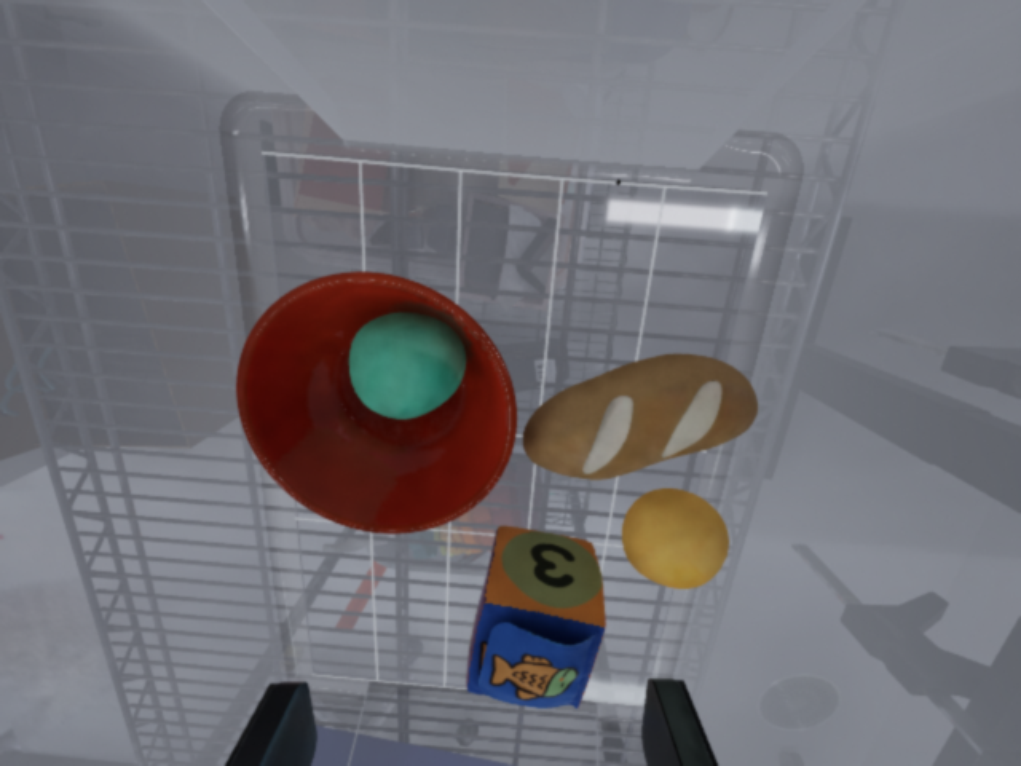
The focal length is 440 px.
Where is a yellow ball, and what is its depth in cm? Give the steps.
Pixel: (651, 530)
Opposite edges: (653, 580), (696, 495)
Apparent size = sqrt((696 - 653)^2 + (580 - 495)^2) = 95 px
Physical size: about 6.1 cm
Depth = focal length * physical size / apparent size = 440 * 6.1 / 95 = 28.3 cm
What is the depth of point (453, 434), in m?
0.302
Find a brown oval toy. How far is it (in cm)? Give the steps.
Pixel: (650, 430)
Opposite edges: (523, 449), (749, 381)
Apparent size = sqrt((749 - 523)^2 + (449 - 381)^2) = 236 px
Physical size: about 13.7 cm
Depth = focal length * physical size / apparent size = 440 * 13.7 / 236 = 25.5 cm
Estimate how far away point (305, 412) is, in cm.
28.6
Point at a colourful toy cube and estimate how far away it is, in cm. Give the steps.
Pixel: (533, 576)
Opposite edges: (478, 604), (602, 635)
Apparent size = sqrt((602 - 478)^2 + (635 - 604)^2) = 128 px
Physical size: about 7.6 cm
Depth = focal length * physical size / apparent size = 440 * 7.6 / 128 = 26.1 cm
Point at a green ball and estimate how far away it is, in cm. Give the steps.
Pixel: (402, 372)
Opposite edges: (349, 366), (465, 366)
Apparent size = 465 - 349 = 116 px
Physical size: about 6.3 cm
Depth = focal length * physical size / apparent size = 440 * 6.3 / 116 = 23.9 cm
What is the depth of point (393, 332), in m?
0.231
